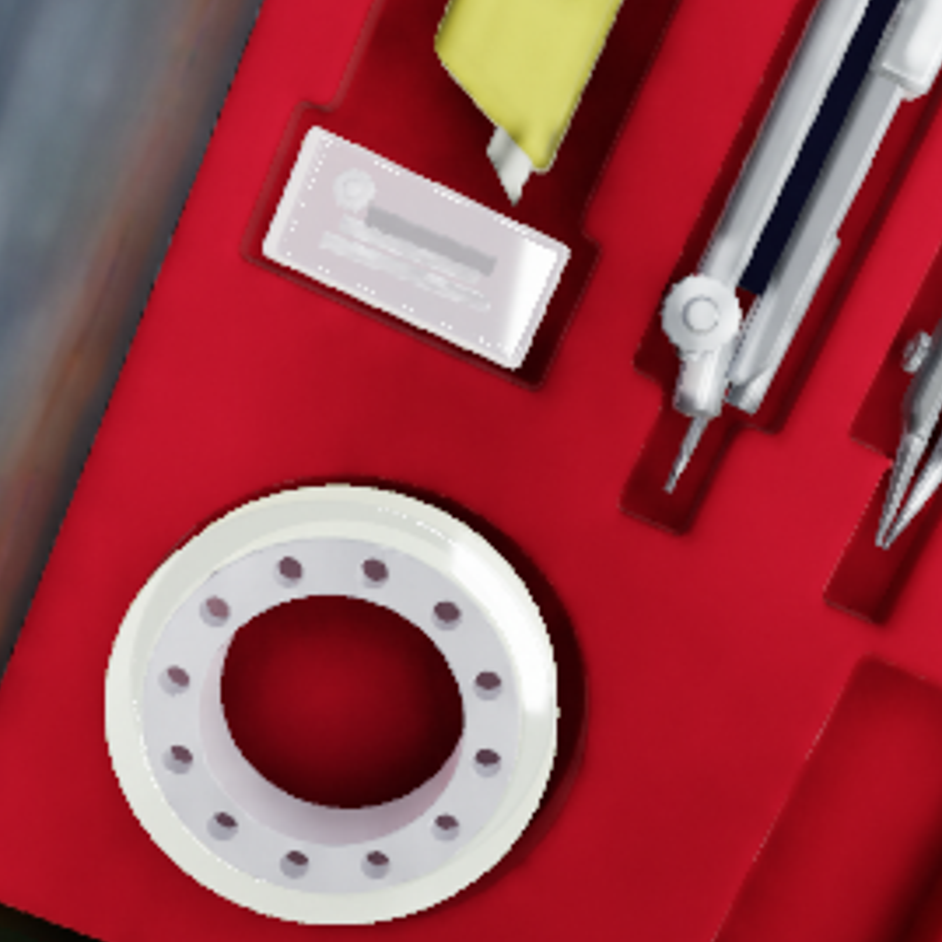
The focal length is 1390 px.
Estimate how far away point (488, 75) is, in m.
0.127
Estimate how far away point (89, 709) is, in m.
0.139
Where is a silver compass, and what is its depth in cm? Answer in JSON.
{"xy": [789, 194], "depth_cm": 13.1}
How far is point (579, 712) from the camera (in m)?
0.149
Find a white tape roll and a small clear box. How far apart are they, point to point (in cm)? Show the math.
White tape roll: pixel (513, 702), depth ~ 13.8 cm
Small clear box: pixel (467, 274), depth ~ 12.9 cm
Gap in the image plane ~ 4.1 cm
Depth gap = 13.8 - 12.9 = 0.9 cm
Distance = sqrt(gap in the image plane**2 + depth gap**2) = sqrt(4.1**2 + 0.9**2) = 4.2 cm
